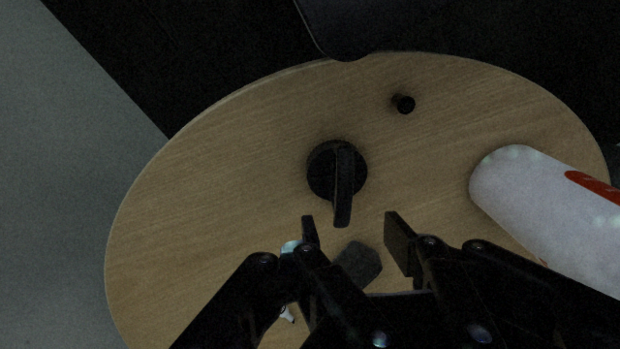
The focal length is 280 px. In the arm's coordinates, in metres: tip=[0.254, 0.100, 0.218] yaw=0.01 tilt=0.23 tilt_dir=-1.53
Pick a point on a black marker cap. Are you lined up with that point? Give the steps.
Black marker cap: pixel (404, 108)
Going straight down, the gripper lands at: (319, 139)
Gap right in the image ~ 0.078 m
Gap up in the image ~ 0.040 m
Image right, in the arm's axes = (cos(yaw), sin(yaw)) = (cos(0.01), sin(0.01)) = (1.000, 0.010)
Image up, in the arm's axes = (-sin(yaw), cos(yaw)) = (-0.010, 1.000)
Move = gap right * image right + gap up * image up = 0.078 * (1.000, 0.010) + 0.040 * (-0.010, 1.000) = (0.078, 0.041) m
Goal = tip + move = (0.254, 0.100) + (0.078, 0.041) = (0.332, 0.141) m
Distance to move = sqrt(0.078**2 + 0.041**2) = 0.088 m
Lined up (within 0.02 m)? 0.088 >= 0.02, so no
